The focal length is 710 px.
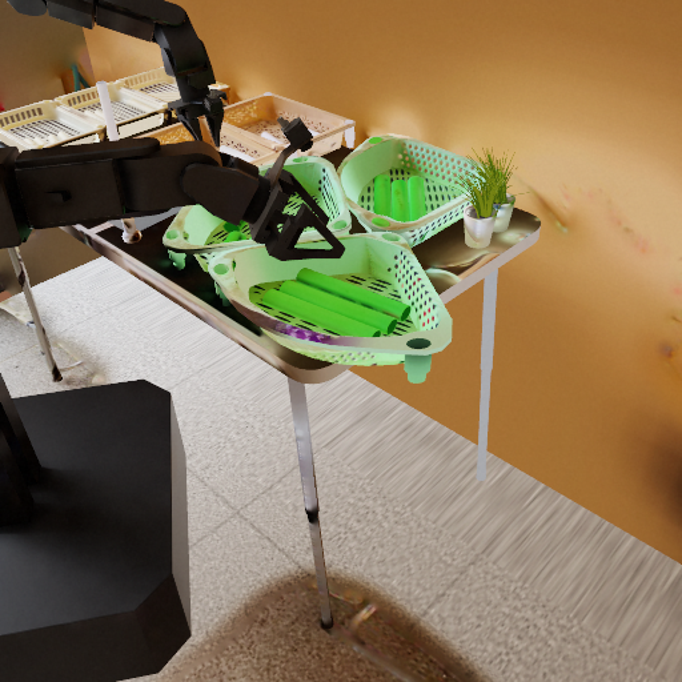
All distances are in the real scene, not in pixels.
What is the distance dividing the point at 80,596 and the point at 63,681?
19.1cm

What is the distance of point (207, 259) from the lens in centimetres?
114.6

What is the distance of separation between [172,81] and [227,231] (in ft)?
2.833

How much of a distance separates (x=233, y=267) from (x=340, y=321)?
0.192 m

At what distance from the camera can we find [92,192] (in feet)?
2.513

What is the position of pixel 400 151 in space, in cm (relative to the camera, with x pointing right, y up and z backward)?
(12.1, 38.6, -144.7)

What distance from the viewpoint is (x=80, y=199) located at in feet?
2.516

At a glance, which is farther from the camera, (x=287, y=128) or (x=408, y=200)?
(x=408, y=200)

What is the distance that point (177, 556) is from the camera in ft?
4.412

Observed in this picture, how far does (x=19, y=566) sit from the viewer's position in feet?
4.146

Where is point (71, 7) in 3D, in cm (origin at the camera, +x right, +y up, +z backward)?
(-47.0, 58.1, -123.9)

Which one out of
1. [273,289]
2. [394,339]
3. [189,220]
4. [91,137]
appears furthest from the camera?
[91,137]

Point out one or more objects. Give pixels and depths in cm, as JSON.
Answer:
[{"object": "potted plant", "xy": [478, 228], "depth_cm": 117.2}, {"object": "long green tube", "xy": [333, 305], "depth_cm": 104.4}]

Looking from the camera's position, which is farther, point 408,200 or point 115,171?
point 408,200

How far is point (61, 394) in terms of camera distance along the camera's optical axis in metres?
1.622

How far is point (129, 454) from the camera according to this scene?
146.9 cm

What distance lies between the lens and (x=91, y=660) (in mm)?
1250

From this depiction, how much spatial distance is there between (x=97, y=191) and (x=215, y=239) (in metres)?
0.484
